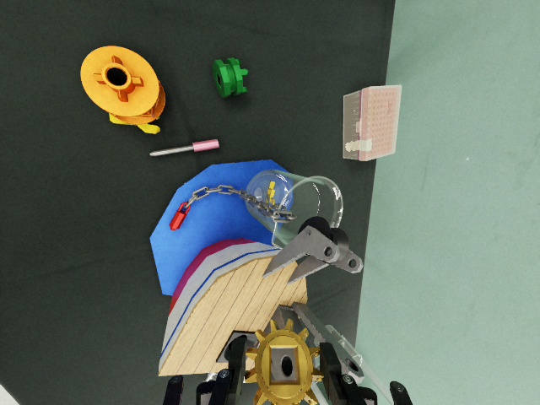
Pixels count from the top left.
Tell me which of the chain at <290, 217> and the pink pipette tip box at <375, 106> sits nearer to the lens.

The chain.

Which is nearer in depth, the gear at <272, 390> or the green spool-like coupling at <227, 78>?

The gear.

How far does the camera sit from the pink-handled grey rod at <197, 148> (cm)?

Around 23.6 cm.

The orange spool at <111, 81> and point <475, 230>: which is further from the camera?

Point <475, 230>.

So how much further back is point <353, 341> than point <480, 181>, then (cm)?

Around 13.2 cm.

